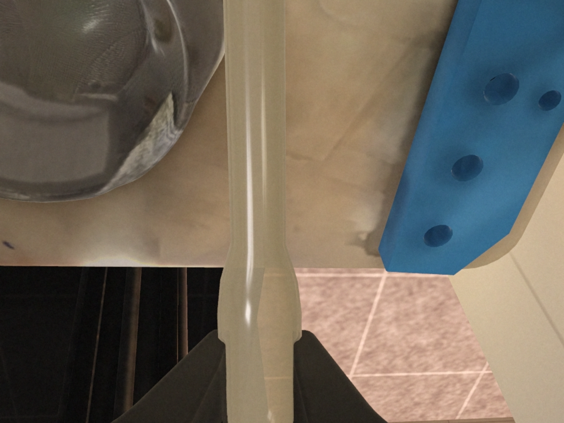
I want to know how far point (310, 247) is from the camera.
A. 554 millimeters B. 259 millimeters
B. 259 millimeters
What's nearer the camera in this picture, point (440, 173) or the thin plastic dropper at pixel (258, 330)?
A. point (440, 173) B. the thin plastic dropper at pixel (258, 330)
B. the thin plastic dropper at pixel (258, 330)
Depth reading at point (88, 101)?
A. 201 millimeters B. 52 millimeters C. 102 millimeters D. 398 millimeters
A. 201 millimeters
How far are point (101, 352) and point (88, 101) from each other?
A. 374 millimeters B. 258 millimeters
A. 374 millimeters
